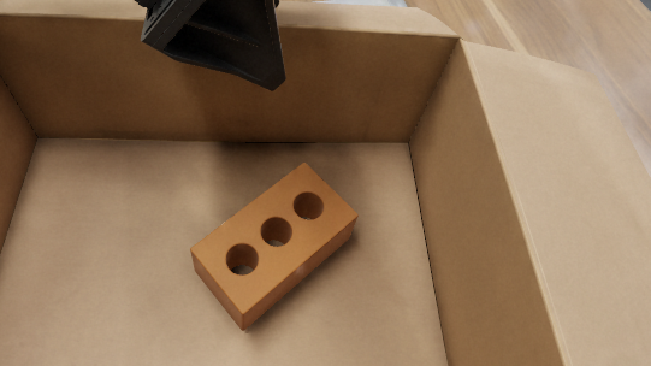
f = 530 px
To fit around the orange-brown block, the fingers should spread 62 mm.
The scene depth at the orange-brown block is 321 mm.
In real life, the orange-brown block is about 103 mm long.
